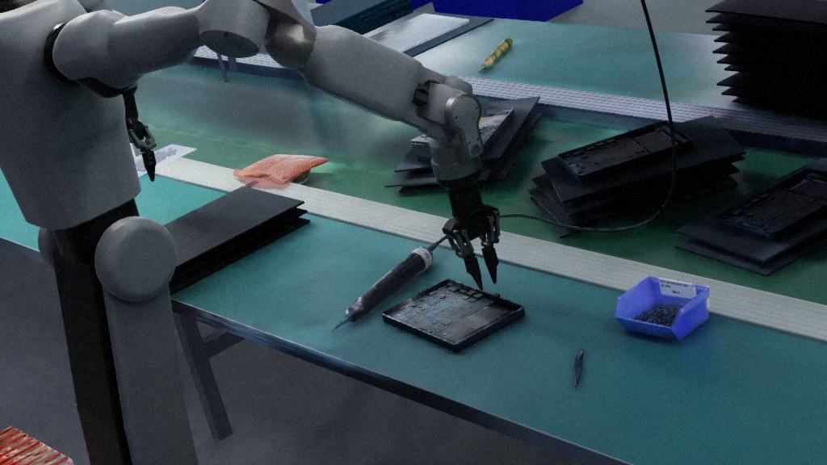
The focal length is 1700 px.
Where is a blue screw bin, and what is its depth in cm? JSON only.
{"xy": [651, 288], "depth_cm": 252.6}
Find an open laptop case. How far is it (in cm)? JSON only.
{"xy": [476, 316], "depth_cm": 263.9}
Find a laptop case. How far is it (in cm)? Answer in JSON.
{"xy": [631, 144], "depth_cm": 303.9}
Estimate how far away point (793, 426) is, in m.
2.14
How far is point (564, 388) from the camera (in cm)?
237.9
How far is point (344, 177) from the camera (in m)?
3.50
